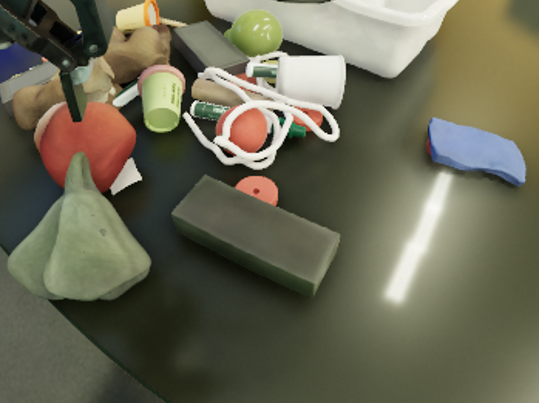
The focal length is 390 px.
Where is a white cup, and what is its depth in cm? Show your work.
Location: (312, 87)
Edges: (276, 77), (344, 83)
Apparent size = sqrt((344 - 276)^2 + (83 - 77)^2) = 68 px
True size: about 6.9 cm
Distance = focal length * true size / apparent size = 390 * 6.9 / 68 = 39.6 cm
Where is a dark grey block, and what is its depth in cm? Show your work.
Location: (260, 230)
Edges: (239, 264), (267, 202)
Apparent size = sqrt((267 - 239)^2 + (264 - 202)^2) = 68 px
True size: about 5.2 cm
Distance = focal length * true size / apparent size = 390 * 5.2 / 68 = 29.8 cm
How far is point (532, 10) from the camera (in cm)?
85.2
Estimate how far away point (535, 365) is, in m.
0.253
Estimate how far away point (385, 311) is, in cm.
27.7
